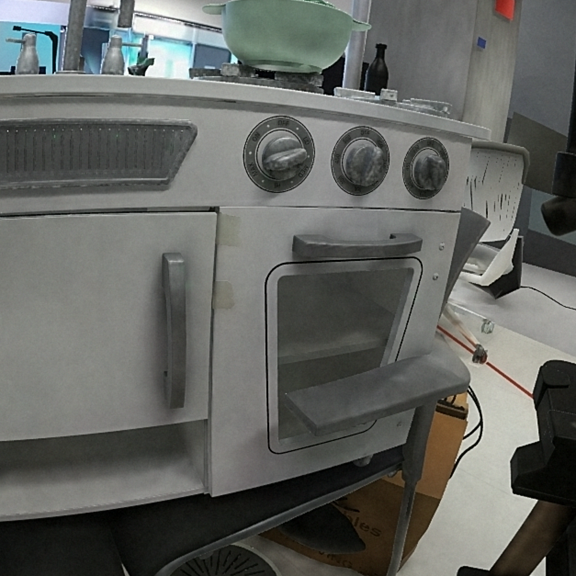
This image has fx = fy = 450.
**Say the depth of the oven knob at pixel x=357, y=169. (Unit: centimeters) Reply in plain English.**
The oven knob at pixel x=357, y=169 sits about 35.0cm away.

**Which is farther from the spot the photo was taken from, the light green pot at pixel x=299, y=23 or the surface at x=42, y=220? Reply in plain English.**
The light green pot at pixel x=299, y=23, by depth.

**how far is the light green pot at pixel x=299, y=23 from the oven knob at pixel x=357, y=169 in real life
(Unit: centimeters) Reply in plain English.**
My estimate is 12.8cm.

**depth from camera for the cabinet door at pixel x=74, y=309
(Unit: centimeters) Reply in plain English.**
Somewhere near 29.7cm.

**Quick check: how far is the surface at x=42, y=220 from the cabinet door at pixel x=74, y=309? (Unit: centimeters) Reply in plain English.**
The distance is about 6.8cm.

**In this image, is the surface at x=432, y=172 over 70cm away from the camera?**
No

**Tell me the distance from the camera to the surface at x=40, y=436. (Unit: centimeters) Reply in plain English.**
It's about 31.9cm away.

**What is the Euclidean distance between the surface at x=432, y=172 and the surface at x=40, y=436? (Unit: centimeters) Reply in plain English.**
It's about 40.7cm.

